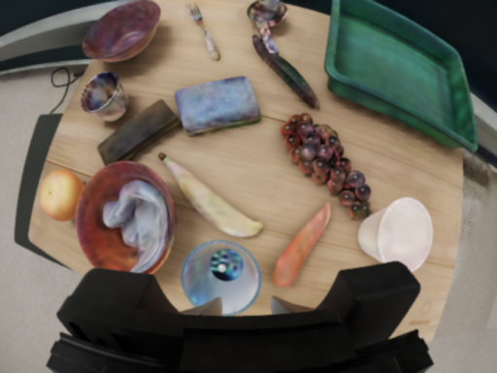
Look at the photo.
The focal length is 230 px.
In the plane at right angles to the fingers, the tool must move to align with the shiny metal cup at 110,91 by 9.0 inches left and 6.2 inches up.
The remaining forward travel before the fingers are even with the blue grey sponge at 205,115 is 8.6 inches.
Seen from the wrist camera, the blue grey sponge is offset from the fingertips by 2.1 inches left.
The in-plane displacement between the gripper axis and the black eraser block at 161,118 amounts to 4.6 inches left and 4.1 inches up.
